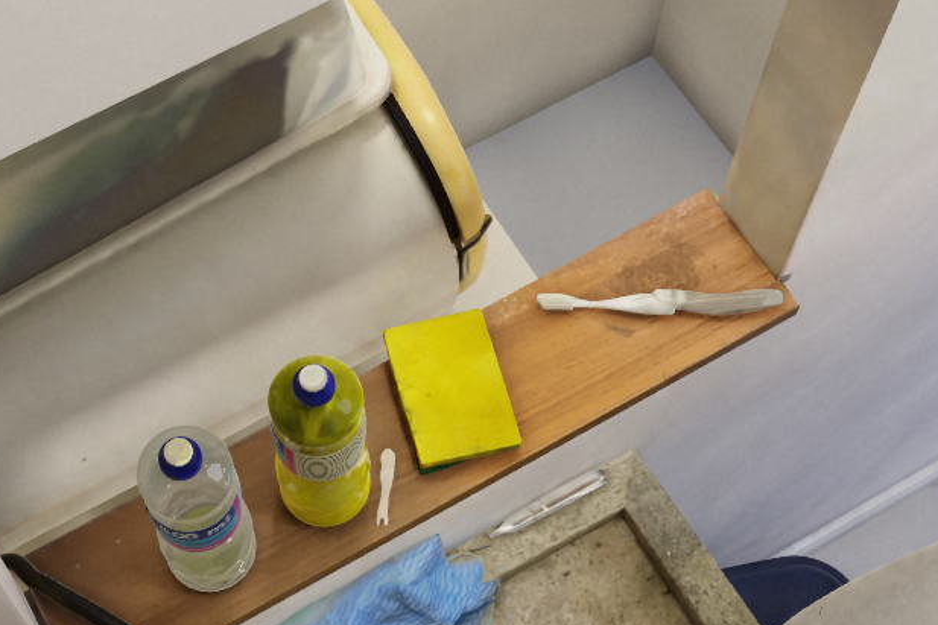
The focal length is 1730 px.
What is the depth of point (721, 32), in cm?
245.2
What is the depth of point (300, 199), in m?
1.242
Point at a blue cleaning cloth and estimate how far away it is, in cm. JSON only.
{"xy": [389, 605], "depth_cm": 137.8}
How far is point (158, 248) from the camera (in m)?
1.234
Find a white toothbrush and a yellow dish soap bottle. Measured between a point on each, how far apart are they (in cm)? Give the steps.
White toothbrush: pixel (680, 301), depth ≈ 127.8 cm
Yellow dish soap bottle: pixel (336, 472), depth ≈ 112.7 cm
Gap across the image ≈ 28.1 cm
Depth gap = 127.8 - 112.7 = 15.1 cm
Straight-line distance = sqrt(gap across the image^2 + depth gap^2) = sqrt(28.1^2 + 15.1^2) = 31.9 cm
